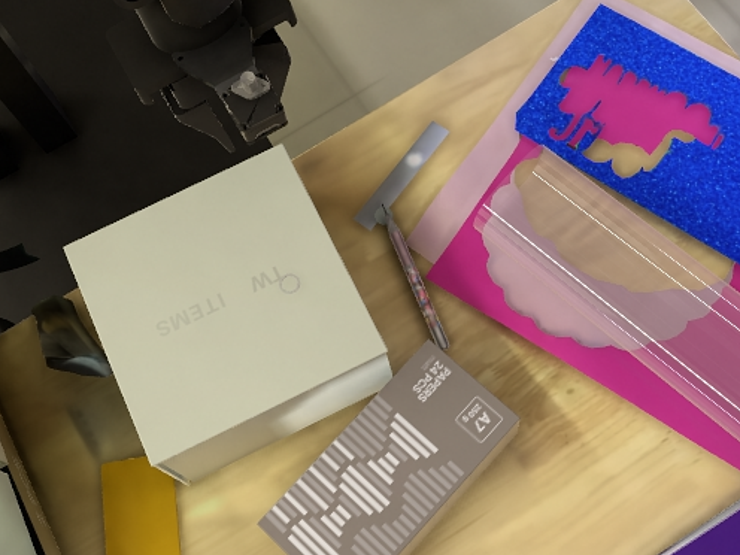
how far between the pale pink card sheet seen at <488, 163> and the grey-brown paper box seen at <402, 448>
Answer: 27 cm
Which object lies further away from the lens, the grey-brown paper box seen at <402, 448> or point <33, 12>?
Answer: Point <33, 12>
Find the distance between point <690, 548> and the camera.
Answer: 79 cm
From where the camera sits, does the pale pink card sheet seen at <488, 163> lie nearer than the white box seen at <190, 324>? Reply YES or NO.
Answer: NO
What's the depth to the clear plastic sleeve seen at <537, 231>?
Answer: 84 cm
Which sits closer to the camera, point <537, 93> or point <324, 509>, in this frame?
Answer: Point <324, 509>
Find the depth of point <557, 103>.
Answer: 93 cm
